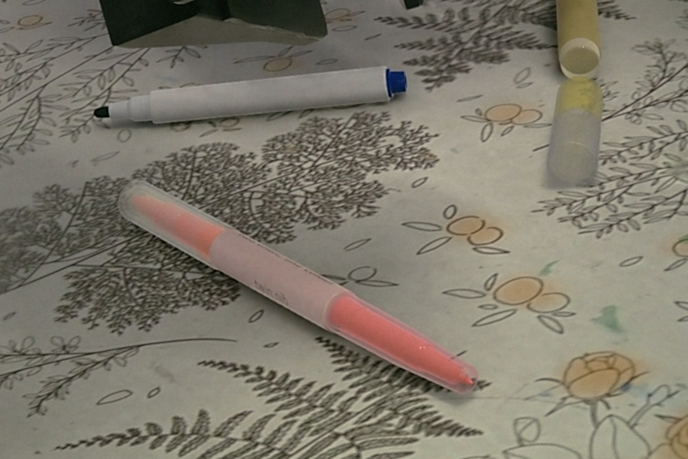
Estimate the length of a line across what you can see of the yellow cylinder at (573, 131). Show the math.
Physical size ≈ 1.3 cm
Edges: (551, 129), (600, 134)
Apparent size = √((600 − 551)² + (134 − 129)²) = 49 px
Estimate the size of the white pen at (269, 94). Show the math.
Physical size ≈ 8.9 cm
Edges: (93, 112), (406, 81)
Apparent size = √((406 − 93)² + (112 − 81)²) = 315 px
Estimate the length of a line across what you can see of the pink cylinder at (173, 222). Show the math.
Physical size ≈ 1.1 cm
Edges: (164, 240), (184, 202)
Apparent size = √((184 − 164)² + (240 − 202)²) = 43 px
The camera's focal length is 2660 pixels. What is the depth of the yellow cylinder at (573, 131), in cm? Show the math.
Distance = focal length × physical size ÷ apparent size = 2660 × 1.3 ÷ 49 = 70.6 cm
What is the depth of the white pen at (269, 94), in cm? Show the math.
Distance = focal length × physical size ÷ apparent size = 2660 × 8.9 ÷ 315 = 75.2 cm
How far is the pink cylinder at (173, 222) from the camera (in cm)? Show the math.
Distance = focal length × physical size ÷ apparent size = 2660 × 1.1 ÷ 43 = 68.0 cm
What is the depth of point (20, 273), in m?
0.69
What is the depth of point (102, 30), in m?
0.81
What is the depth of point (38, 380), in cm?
63.8
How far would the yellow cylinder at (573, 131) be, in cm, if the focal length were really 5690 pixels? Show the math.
Distance = focal length × physical size ÷ apparent size = 5690 × 1.3 ÷ 49 = 151.0 cm
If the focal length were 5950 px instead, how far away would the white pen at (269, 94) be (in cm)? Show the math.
Distance = focal length × physical size ÷ apparent size = 5950 × 8.9 ÷ 315 = 168.1 cm
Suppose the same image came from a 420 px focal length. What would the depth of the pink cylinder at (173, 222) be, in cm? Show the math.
Distance = focal length × physical size ÷ apparent size = 420 × 1.1 ÷ 43 = 10.7 cm
